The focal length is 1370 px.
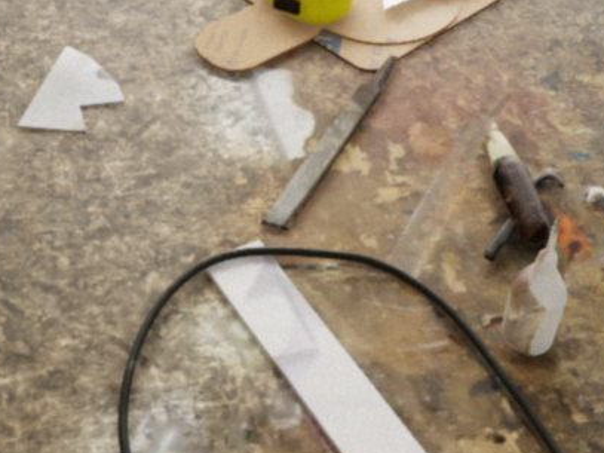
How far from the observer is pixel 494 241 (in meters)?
1.032

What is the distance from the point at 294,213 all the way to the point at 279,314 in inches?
4.22

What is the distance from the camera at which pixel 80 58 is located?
3.883 ft

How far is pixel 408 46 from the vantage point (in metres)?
1.229

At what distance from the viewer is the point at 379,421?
909 mm

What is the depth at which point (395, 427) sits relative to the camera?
2.972 feet

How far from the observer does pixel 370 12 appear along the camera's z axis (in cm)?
126.0

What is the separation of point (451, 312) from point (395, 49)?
1.073ft

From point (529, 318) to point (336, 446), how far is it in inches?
6.34

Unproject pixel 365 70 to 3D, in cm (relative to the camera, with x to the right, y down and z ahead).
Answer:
(5.6, -13.7, 120.1)

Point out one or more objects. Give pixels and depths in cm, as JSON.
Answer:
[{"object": "glue bottle", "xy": [527, 326], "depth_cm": 94.2}, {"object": "notched white offcut", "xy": [79, 89], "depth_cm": 115.1}, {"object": "flat metal file", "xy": [302, 193], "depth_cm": 106.9}]

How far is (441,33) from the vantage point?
4.103ft

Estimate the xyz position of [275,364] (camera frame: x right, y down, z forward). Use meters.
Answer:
(-0.018, 0.094, 0.943)

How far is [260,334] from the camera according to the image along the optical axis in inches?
37.75
